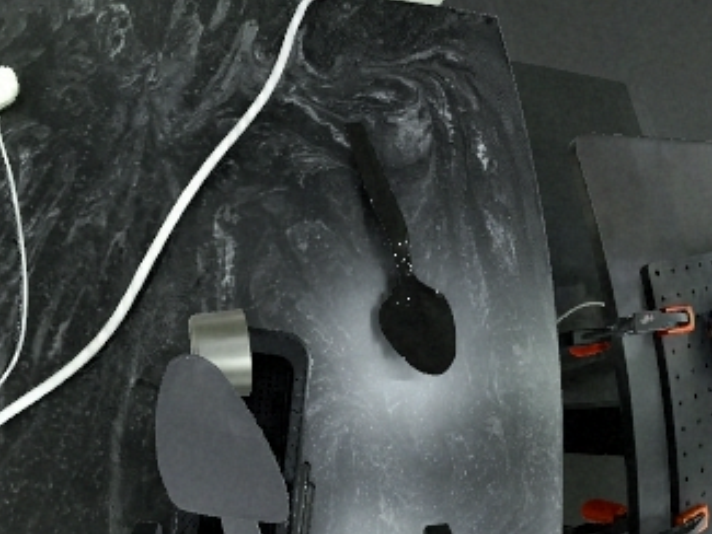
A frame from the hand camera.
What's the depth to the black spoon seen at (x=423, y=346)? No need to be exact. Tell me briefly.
Around 36 cm.
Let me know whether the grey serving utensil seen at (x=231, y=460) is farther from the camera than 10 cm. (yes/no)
yes
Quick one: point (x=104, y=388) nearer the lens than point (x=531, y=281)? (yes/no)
yes
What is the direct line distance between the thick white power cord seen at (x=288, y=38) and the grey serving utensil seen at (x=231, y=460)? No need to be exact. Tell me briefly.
They're about 36 cm apart.
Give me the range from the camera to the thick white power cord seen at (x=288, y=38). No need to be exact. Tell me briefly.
Approximately 40 cm.
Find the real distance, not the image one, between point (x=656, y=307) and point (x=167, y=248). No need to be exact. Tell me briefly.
The distance is about 44 cm.
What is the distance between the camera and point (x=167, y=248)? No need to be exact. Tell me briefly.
Roughly 36 cm.
